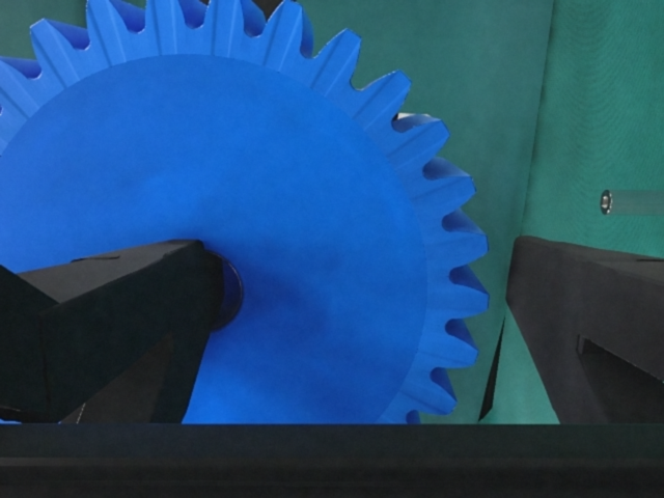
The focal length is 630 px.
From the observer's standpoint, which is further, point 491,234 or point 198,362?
point 491,234

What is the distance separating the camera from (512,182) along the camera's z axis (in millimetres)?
579

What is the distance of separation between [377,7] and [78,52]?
0.487m

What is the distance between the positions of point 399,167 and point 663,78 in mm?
311

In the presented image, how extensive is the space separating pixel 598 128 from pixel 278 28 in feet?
1.276

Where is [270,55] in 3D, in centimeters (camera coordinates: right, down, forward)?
(-0.9, -3.0, 9.7)

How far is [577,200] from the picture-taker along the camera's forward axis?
467 mm

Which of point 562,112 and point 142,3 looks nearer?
point 562,112

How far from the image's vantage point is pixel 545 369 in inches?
3.84

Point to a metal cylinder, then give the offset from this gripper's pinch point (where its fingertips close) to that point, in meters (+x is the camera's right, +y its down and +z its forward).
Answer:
[643,208], offset (0.137, -0.026, 0.179)

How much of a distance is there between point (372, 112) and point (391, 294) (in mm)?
30

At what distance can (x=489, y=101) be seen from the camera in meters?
0.563

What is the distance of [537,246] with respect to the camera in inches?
4.00

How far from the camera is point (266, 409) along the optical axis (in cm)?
11.1

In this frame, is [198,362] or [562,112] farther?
[562,112]

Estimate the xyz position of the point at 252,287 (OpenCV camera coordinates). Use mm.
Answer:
(-13, 7, 106)

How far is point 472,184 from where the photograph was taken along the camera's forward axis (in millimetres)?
101

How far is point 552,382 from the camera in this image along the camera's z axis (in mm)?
95
